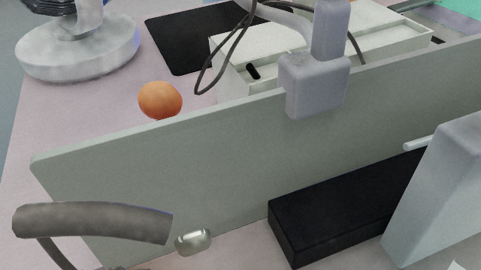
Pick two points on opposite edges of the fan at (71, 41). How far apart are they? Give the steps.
Real span: about 21.6 cm
Edges: (18, 41), (139, 41)
Apparent span = 139 - 18 = 121 px
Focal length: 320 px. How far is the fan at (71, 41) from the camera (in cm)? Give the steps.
Depth = focal length * real span / apparent span = 320 * 21.6 / 121 = 57.1 cm
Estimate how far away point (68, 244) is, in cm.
32.9
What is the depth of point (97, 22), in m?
0.51
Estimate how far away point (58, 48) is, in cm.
55.0
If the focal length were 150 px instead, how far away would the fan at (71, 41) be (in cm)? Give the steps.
Depth = focal length * real span / apparent span = 150 * 21.6 / 121 = 26.8 cm
